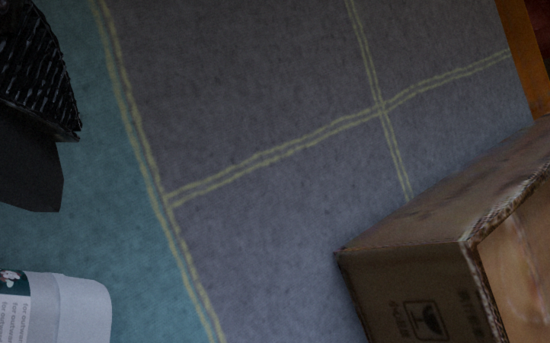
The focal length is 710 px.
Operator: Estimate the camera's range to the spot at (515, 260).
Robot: About 41.9 centimeters from the camera.
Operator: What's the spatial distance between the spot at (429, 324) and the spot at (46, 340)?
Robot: Around 18.4 centimeters.
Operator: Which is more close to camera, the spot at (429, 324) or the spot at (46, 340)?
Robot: The spot at (46, 340), I think.
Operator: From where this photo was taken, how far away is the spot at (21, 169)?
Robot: About 16.1 centimeters from the camera.
